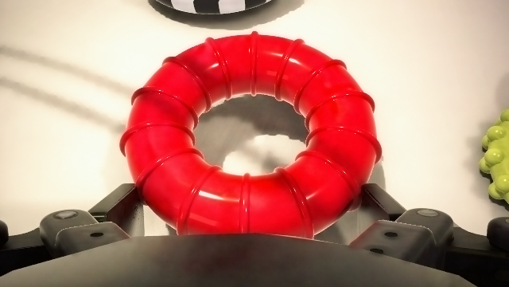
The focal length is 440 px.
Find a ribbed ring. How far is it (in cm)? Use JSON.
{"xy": [350, 142], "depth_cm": 14.7}
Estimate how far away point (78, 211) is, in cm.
11.0
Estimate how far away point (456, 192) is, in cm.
17.8
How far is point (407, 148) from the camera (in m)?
0.192
